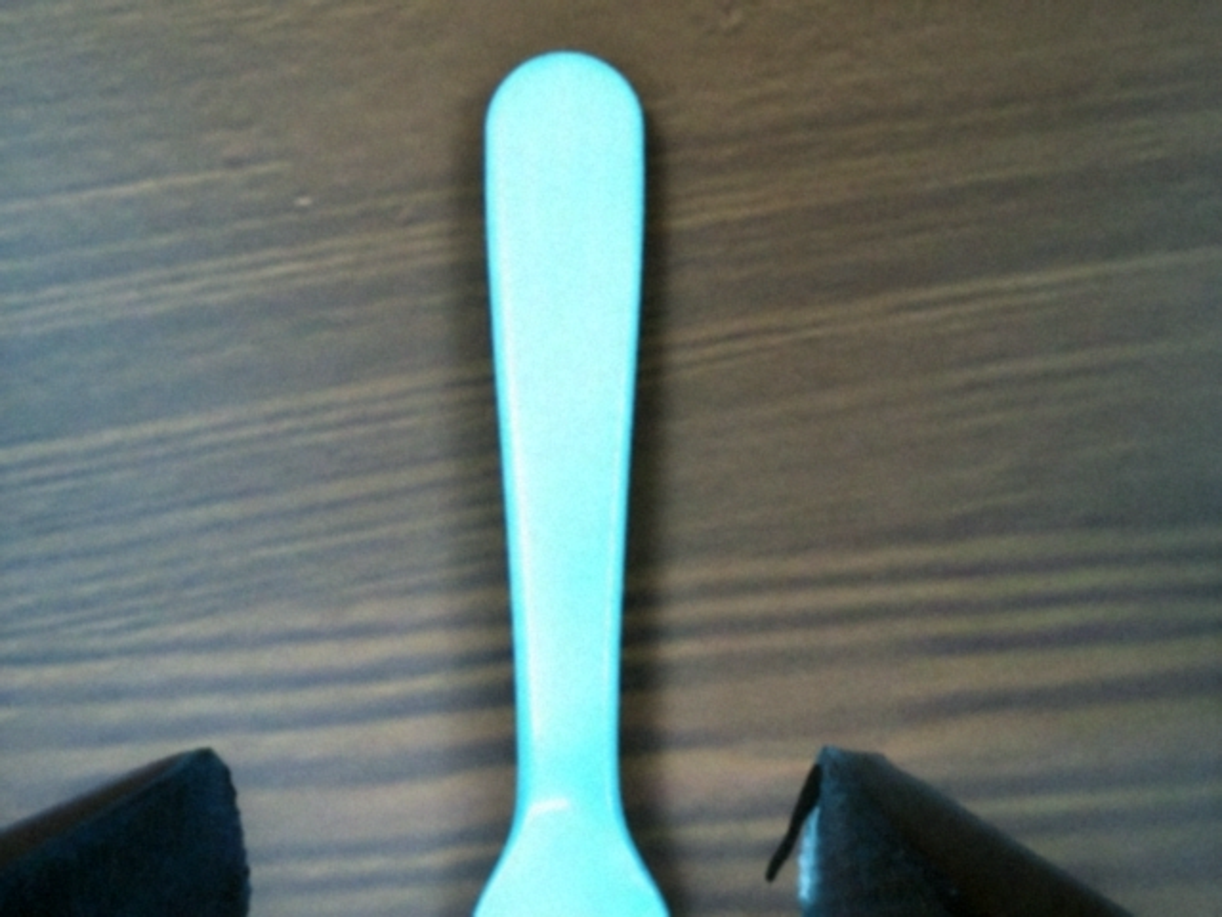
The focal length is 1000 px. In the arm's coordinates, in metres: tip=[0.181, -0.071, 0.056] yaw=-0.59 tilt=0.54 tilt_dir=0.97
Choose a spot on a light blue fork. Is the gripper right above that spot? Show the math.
Light blue fork: at (592, 113)
Where the gripper would land: (553, 770)
Offset right in the picture ~ 0.004 m
Offset up in the picture ~ 0.087 m
Picture right, in the arm's axes = (cos(yaw), sin(yaw)) = (cos(-0.59), sin(-0.59)) = (0.831, -0.556)
Picture up, in the arm's axes = (-sin(yaw), cos(yaw)) = (0.556, 0.831)
Move = offset right * picture right + offset up * picture up = 0.004 * (0.831, -0.556) + 0.087 * (0.556, 0.831) = (0.052, 0.070) m
Goal = tip + move = (0.181, -0.071) + (0.052, 0.070) = (0.233, -0.001) m
Distance to move = sqrt(0.052**2 + 0.070**2) = 0.087 m
Lined up (within 0.02 m)? 0.087 >= 0.02, so no
